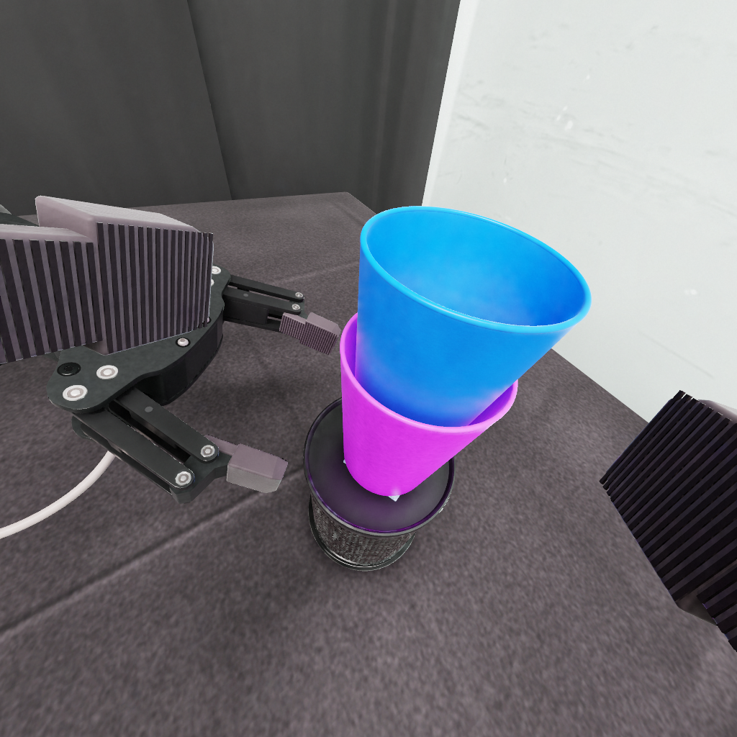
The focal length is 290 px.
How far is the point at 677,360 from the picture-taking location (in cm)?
48.8

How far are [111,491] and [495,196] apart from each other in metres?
0.833

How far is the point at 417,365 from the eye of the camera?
7.2cm

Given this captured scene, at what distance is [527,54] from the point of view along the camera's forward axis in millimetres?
540

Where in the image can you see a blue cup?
(472,280)

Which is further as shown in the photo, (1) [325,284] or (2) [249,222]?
(2) [249,222]

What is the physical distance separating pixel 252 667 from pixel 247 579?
4.5 cm

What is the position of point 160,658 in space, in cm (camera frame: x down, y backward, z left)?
(16.9, -17.1, 12.1)

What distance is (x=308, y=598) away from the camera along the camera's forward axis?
19.6 cm

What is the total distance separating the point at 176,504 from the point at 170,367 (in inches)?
6.78

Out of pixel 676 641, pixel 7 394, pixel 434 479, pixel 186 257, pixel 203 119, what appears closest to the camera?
pixel 186 257

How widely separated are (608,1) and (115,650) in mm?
908

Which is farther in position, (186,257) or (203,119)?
(203,119)

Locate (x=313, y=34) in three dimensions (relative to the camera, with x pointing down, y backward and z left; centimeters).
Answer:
(-60.2, -52.6, 9.9)

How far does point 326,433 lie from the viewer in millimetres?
171

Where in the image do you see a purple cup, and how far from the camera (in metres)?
[381,465], 0.116 metres

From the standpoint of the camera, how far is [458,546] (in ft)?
0.740

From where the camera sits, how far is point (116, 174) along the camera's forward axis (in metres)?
0.531

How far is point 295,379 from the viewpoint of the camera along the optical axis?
316 mm
